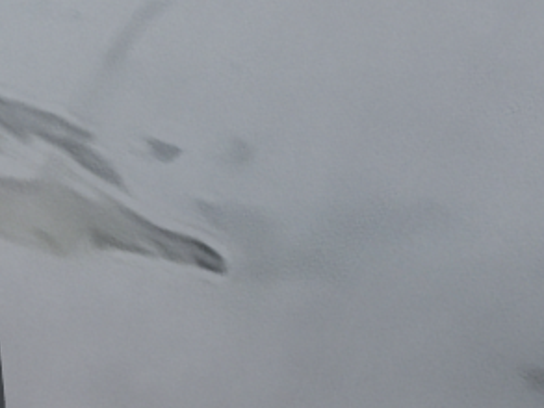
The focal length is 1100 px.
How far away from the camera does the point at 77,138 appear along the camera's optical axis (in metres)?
0.171

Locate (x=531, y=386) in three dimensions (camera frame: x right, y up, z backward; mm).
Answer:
(41, -29, -174)

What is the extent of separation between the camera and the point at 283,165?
173 mm

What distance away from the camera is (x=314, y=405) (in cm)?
17.3

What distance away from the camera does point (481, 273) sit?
174mm

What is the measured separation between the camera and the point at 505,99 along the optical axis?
174 millimetres

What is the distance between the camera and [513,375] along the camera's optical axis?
0.570 feet

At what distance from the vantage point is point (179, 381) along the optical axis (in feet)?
0.566

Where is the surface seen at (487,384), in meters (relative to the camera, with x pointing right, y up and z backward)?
(0.034, -0.028, -0.174)

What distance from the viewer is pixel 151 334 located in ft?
0.565

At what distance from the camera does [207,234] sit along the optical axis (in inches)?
6.78

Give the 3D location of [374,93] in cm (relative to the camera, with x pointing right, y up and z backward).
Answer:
(1.6, 1.7, -17.3)
